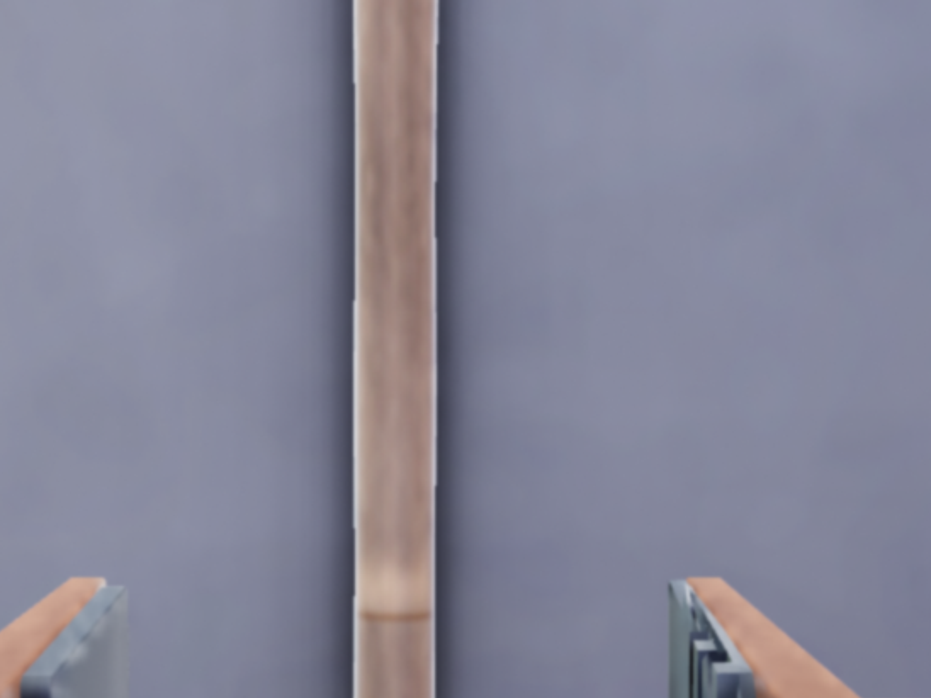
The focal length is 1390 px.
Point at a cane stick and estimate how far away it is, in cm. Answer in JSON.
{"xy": [406, 530], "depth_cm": 34.0}
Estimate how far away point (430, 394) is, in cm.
34.2
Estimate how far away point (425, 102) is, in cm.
33.5
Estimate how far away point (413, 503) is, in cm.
34.0
